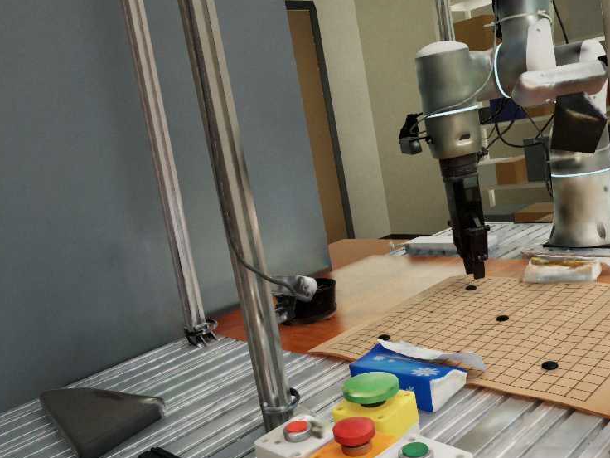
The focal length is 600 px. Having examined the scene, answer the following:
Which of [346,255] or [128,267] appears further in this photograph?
[346,255]

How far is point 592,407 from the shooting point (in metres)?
0.677

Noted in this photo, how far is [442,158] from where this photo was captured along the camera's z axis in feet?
3.660

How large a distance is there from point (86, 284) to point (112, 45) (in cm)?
45.9

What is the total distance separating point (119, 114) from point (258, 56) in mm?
384

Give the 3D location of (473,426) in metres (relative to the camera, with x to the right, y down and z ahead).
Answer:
(0.200, 0.233, 0.714)

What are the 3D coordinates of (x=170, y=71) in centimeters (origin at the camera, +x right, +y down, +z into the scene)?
(-27.8, -32.5, 125.2)

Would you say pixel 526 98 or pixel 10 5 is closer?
pixel 526 98

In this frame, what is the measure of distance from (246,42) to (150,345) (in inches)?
27.71

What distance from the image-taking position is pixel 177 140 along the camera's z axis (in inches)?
49.73

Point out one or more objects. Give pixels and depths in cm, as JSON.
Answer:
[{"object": "round black container", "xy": [292, 323], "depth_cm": 117.4}]

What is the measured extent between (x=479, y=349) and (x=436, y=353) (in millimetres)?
105

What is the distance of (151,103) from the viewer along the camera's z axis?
1.117 meters

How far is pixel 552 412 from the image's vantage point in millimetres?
692

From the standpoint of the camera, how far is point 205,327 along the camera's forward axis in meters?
1.186

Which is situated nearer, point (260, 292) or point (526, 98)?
point (526, 98)

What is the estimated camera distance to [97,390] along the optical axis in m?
0.956

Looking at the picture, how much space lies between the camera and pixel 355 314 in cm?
117.7
